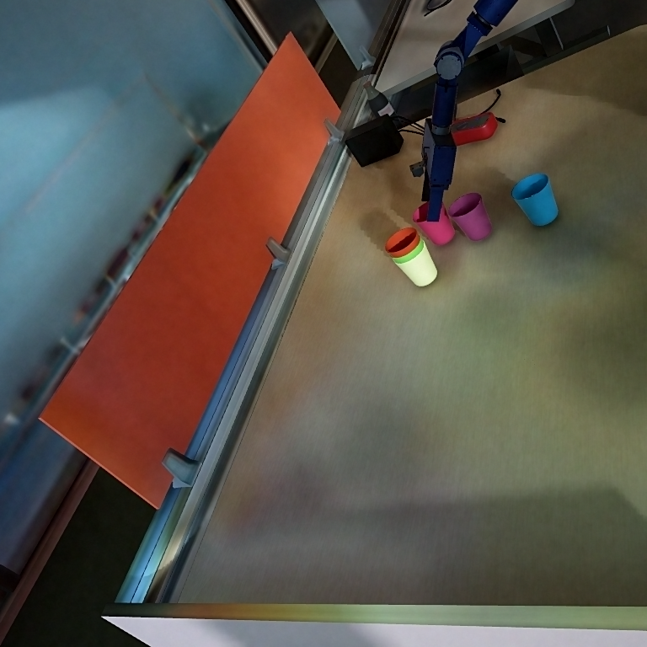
If I'm looking through this camera, how far away is the orange plastic cup @ <395, 243>? Round it. Reply in plain English. Answer: The orange plastic cup @ <395, 243> has a depth from the camera of 5 feet.
Tell me how far into the scene the black box @ <371, 136> sits, measured from the camera. Round it. Reply in plain English. Answer: Seen from the camera, the black box @ <371, 136> lies at a depth of 7 feet.
Need depth of the surface at <479, 228> from the camera. Round it. Reply in plain English. Answer: From where the picture was taken, the surface at <479, 228> is about 5 feet away.
distance from camera to the pale yellow plastic cup @ <426, 274>? Round it. Reply in plain English. Answer: In this image, the depth of the pale yellow plastic cup @ <426, 274> is roughly 5 feet.
Checking: how far is the purple plastic cup @ <470, 221> from my camera right now? Round it. Reply in plain English. Answer: The depth at the purple plastic cup @ <470, 221> is 5 feet.
